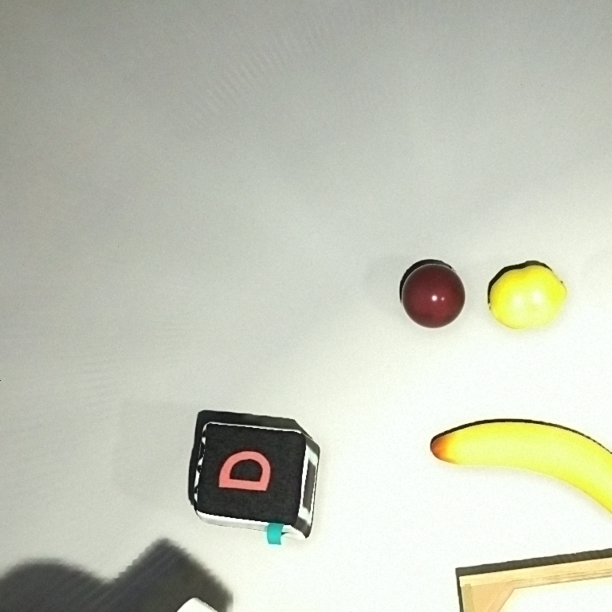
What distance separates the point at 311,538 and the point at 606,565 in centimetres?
24.6

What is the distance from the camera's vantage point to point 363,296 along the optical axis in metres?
1.831

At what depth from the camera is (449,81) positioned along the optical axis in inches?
73.14

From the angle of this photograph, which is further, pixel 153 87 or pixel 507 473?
pixel 153 87

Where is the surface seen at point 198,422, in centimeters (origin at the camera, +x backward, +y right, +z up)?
(-183.7, -8.8, -9.5)

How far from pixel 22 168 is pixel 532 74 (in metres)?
0.442

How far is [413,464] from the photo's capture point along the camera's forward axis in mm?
1789

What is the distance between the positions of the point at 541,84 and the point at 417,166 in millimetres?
121

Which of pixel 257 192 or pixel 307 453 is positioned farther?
pixel 257 192

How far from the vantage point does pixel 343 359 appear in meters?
1.822

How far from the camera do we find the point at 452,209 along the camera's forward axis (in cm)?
183.2

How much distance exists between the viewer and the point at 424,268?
5.845ft

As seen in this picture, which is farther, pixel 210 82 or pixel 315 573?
pixel 210 82

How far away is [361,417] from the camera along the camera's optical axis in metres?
1.808

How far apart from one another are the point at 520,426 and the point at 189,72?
42.9 cm

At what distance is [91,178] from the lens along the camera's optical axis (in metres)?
1.909

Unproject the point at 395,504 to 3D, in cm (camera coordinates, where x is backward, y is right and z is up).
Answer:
(-178.5, 7.1, -15.8)
